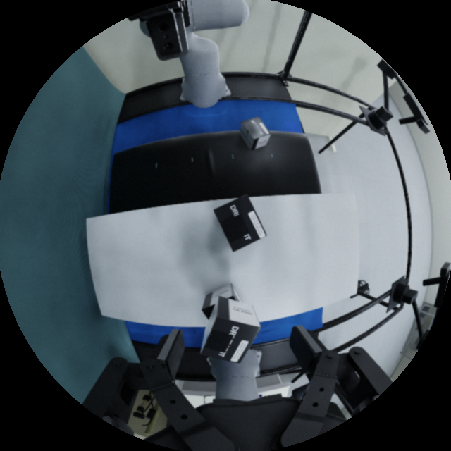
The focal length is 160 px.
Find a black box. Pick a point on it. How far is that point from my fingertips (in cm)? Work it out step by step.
Where the fingertips would meet: pixel (237, 336), depth ~ 10.4 cm
Black box: pixel (246, 226), depth ~ 19.1 cm
Forward = object depth - fingertip depth = 19.1 - 10.4 = 8.7 cm
Right of the fingertips ~ 1.6 cm
Down from the fingertips ~ -8.7 cm
Straight-line distance = sqrt(forward**2 + right**2 + down**2) = sqrt(8.7**2 + 1.6**2 + (-8.7)**2) = 12.4 cm
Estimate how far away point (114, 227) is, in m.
0.244
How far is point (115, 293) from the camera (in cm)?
23.9
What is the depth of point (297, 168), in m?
0.356
